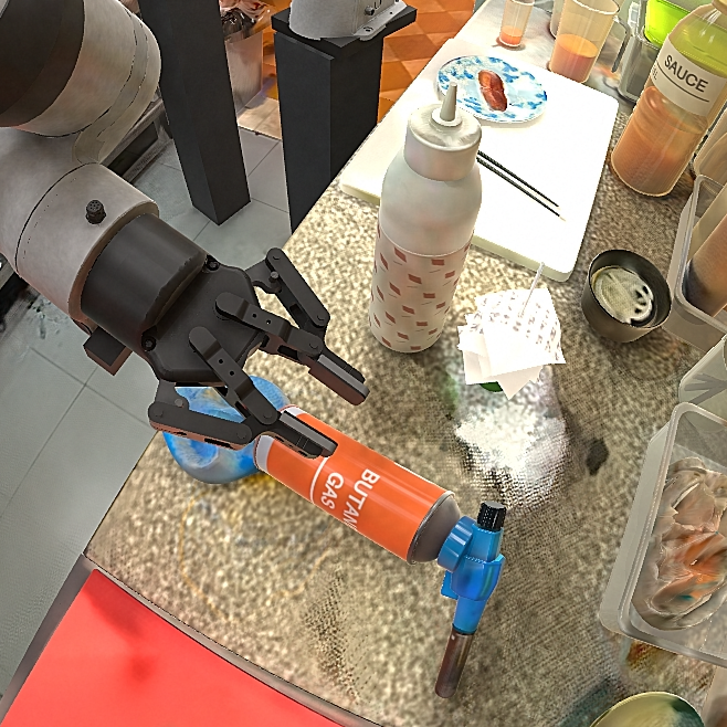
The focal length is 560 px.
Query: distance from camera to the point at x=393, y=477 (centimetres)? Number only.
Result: 41.3
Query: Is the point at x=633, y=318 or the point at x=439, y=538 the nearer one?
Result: point at x=439, y=538
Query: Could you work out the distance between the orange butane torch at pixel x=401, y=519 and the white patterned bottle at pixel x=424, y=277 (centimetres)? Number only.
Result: 18.8
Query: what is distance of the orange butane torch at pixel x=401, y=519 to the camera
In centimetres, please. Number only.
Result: 39.3
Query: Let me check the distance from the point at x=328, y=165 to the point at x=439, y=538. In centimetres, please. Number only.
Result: 84.5
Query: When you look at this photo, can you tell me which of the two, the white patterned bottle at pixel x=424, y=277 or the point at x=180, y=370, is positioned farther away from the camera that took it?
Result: white patterned bottle at pixel x=424, y=277
